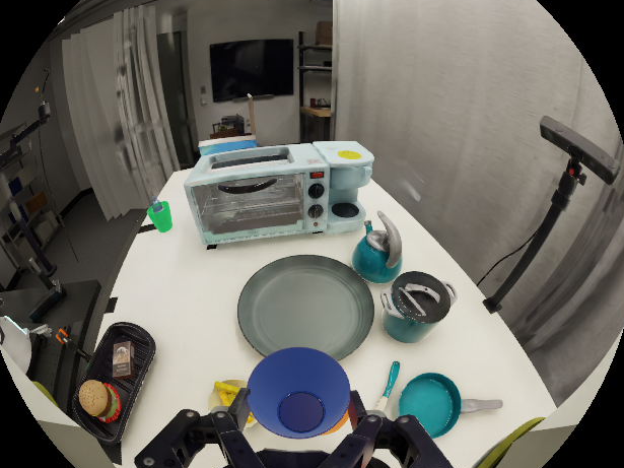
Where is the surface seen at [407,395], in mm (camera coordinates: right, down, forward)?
(155, 259, 277)

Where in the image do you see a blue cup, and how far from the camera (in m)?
(287, 382), 0.189 m

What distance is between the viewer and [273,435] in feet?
0.773

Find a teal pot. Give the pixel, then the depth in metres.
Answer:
(414,331), 0.322 metres

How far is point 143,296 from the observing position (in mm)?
418

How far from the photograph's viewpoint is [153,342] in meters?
0.309

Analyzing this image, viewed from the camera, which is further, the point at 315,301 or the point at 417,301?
the point at 315,301

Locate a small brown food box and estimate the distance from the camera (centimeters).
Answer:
[124, 349], 28.9 centimeters

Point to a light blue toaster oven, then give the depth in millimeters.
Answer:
[296,198], 503 millimeters

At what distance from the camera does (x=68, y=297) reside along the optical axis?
0.344 meters

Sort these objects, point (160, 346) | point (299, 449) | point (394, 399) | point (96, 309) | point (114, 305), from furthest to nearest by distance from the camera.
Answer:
point (96, 309) > point (114, 305) > point (160, 346) > point (394, 399) > point (299, 449)

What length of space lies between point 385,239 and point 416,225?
24.9cm

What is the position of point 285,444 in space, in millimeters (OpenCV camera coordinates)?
(-37, 302, 225)

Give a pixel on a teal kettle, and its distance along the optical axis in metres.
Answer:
(373, 259), 0.452 metres

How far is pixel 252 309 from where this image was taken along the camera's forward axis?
410 mm

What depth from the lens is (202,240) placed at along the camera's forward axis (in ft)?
1.690

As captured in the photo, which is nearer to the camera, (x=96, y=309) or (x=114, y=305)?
(x=114, y=305)

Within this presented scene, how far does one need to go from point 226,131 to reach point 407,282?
95.1 cm

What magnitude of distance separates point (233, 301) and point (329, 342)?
0.211m

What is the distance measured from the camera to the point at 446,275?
1.591ft

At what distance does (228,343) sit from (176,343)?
0.111m

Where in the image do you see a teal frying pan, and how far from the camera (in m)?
(433, 393), 0.273 m

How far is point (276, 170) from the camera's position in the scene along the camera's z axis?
0.454m
